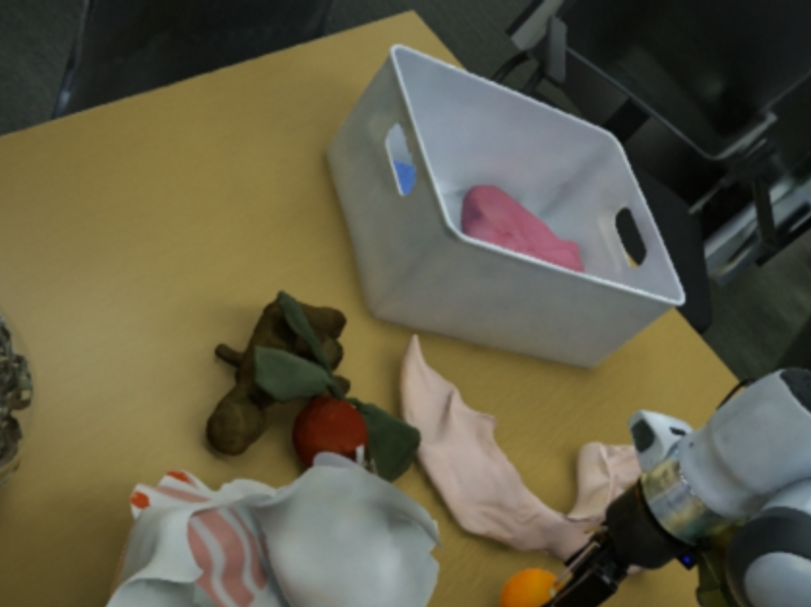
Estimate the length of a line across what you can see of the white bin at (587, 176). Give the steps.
Physical size: about 45.7 cm
Edge pixels: (327, 156), (683, 303)
Apparent size = sqrt((683 - 327)^2 + (303 - 156)^2) = 385 px
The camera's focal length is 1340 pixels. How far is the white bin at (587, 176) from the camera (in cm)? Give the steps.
Depth = focal length * physical size / apparent size = 1340 * 45.7 / 385 = 159.1 cm
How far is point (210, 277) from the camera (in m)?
1.324
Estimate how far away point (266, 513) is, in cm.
110.1
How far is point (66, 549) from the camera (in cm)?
103.9
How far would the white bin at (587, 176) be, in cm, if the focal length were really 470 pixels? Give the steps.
Depth = focal length * physical size / apparent size = 470 * 45.7 / 385 = 55.8 cm
